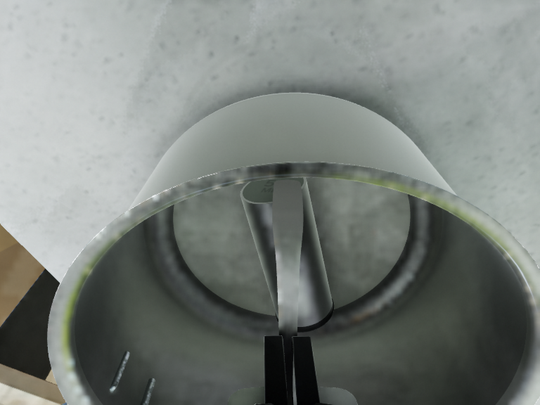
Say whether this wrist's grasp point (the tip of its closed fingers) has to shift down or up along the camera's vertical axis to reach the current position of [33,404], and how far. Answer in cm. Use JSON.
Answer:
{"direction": "down", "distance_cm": 23.2}

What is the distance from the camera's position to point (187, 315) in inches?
9.69

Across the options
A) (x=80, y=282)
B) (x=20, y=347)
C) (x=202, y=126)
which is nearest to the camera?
(x=80, y=282)

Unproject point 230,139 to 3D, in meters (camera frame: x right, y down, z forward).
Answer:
(-0.014, -0.022, 0.144)

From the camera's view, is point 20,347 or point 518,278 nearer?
point 518,278

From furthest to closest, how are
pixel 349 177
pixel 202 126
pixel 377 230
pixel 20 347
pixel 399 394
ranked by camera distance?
pixel 20 347 → pixel 377 230 → pixel 399 394 → pixel 202 126 → pixel 349 177

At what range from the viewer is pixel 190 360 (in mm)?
227

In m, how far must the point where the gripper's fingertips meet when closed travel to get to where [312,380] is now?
0.03

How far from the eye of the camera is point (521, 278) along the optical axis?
0.12 m

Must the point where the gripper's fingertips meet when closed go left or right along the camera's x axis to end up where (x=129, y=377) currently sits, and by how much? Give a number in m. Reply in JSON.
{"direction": "left", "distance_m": 0.070}

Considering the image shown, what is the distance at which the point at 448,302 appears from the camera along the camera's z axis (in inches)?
8.11

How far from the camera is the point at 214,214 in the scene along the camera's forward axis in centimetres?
22.8

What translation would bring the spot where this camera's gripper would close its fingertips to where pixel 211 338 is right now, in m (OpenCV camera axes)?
(-0.042, 0.020, 0.084)

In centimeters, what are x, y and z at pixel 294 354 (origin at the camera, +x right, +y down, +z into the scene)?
(0.9, 5.4, 14.9)

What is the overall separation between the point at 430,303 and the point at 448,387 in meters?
0.04

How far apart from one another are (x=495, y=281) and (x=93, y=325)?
0.16m

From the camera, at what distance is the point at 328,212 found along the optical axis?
22.6 cm

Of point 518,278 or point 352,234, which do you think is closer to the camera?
point 518,278

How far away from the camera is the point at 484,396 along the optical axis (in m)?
0.17

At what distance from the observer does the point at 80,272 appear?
0.408 ft

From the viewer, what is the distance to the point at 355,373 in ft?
0.77

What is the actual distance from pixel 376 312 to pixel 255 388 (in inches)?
5.43

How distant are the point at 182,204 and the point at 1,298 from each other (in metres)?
1.62

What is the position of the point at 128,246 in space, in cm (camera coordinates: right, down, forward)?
(-6.7, 2.1, 19.8)

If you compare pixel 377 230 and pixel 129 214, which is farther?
pixel 377 230

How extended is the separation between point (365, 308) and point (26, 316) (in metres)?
0.65

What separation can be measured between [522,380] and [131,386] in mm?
157
